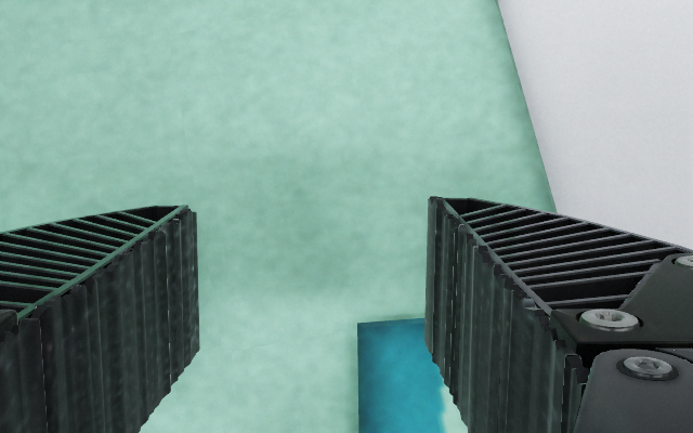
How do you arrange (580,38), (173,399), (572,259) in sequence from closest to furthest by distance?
(572,259) → (173,399) → (580,38)

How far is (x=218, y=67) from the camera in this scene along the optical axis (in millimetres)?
181

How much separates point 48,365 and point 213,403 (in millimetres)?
86

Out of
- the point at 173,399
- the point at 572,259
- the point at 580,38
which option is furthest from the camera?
the point at 580,38

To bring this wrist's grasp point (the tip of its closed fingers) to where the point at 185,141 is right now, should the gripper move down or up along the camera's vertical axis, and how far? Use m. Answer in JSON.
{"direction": "up", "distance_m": 0.026}

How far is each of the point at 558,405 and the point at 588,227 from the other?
0.053 meters

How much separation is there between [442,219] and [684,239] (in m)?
0.078

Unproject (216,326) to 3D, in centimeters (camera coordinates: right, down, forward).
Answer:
(-2.7, 2.3, 16.9)

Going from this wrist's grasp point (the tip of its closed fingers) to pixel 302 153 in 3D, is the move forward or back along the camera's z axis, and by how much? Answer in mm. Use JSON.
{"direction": "forward", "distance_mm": 35}

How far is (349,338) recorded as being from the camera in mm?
169

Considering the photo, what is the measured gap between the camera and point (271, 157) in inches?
6.97

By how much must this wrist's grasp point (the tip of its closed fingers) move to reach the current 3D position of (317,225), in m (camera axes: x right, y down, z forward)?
(0.000, -0.008, 0.031)

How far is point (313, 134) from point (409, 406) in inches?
2.38

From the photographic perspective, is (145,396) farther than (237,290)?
No

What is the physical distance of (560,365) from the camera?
7.1 centimetres

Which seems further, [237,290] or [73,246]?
[237,290]

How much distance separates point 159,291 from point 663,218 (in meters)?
0.114

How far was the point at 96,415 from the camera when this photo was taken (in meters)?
0.096

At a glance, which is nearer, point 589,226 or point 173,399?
point 589,226

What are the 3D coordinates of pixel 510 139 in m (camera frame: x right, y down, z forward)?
(0.035, -0.017, 0.178)

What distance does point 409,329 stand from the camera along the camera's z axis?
0.542 feet

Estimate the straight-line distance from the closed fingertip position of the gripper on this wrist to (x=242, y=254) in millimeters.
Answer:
34

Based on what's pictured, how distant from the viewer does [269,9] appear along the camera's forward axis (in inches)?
7.26

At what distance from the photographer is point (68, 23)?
183 millimetres

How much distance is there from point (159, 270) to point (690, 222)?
0.118m

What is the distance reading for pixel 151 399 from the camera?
11.7cm

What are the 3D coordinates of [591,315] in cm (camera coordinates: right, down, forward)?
(2.2, 0.9, 7.5)
